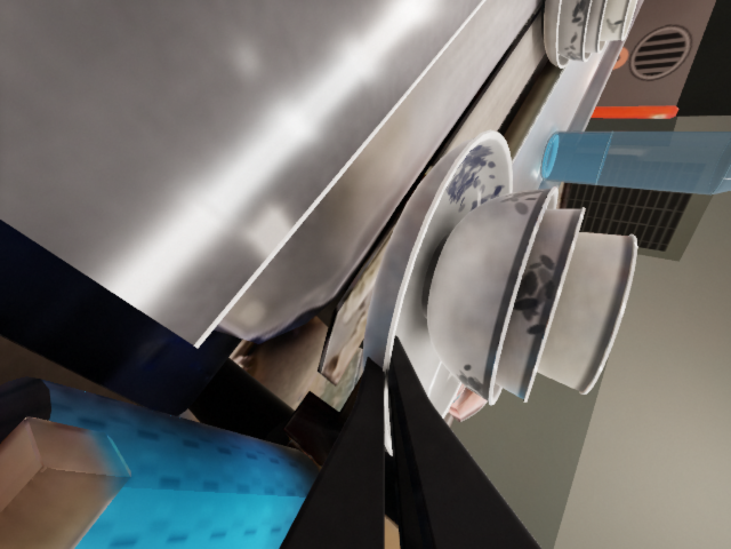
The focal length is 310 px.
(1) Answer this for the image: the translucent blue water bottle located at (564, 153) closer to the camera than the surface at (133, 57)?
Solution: Nope
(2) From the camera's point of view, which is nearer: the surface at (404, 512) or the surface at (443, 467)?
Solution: The surface at (443, 467)
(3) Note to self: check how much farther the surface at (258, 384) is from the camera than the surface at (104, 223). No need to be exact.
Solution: 38cm
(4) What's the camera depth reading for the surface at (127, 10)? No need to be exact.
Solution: 6cm
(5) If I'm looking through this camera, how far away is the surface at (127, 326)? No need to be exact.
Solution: 30cm
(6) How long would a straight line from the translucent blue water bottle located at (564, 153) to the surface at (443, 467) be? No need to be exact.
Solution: 49cm
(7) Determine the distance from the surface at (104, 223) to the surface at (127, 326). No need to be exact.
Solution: 30cm
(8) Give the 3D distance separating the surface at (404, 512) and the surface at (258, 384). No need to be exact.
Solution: 41cm
